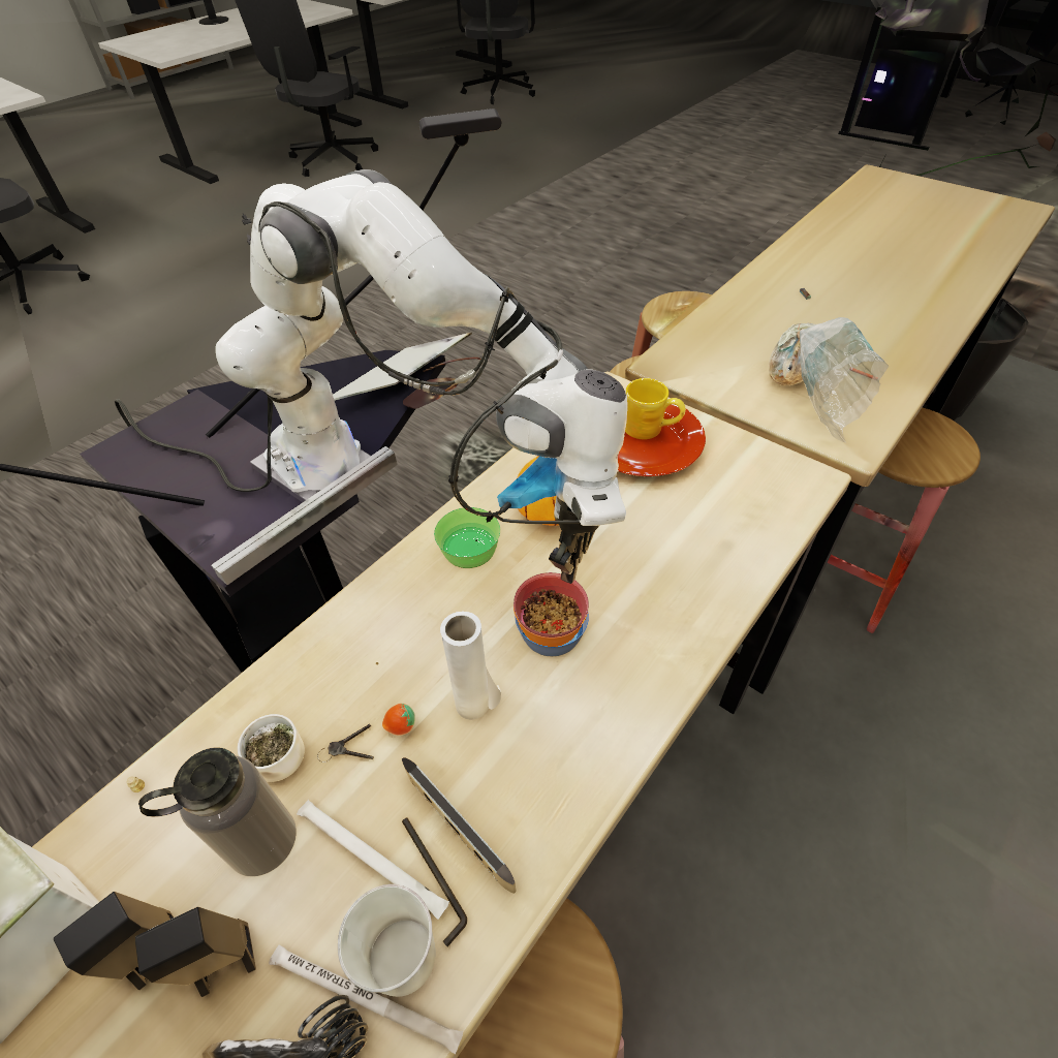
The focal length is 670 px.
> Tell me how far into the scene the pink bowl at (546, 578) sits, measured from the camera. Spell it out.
forty-three inches
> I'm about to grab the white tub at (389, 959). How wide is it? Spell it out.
four inches
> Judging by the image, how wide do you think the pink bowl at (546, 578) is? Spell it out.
five inches
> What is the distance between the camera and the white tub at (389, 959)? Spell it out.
thirty-two inches
